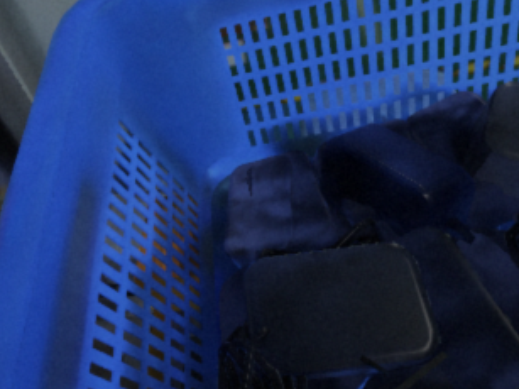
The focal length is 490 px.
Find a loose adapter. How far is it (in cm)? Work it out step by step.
Pixel: (377, 320)
Edge pixels: (265, 337), (434, 315)
Span in pixels = sqrt((434 - 265)**2 + (337 - 315)**2) = 170 px
Real span ~ 5.3 cm
Distance = focal length * real span / span in pixels = 490 * 5.3 / 170 = 15.3 cm
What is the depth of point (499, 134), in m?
0.19
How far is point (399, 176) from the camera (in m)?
0.20
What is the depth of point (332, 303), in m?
0.16
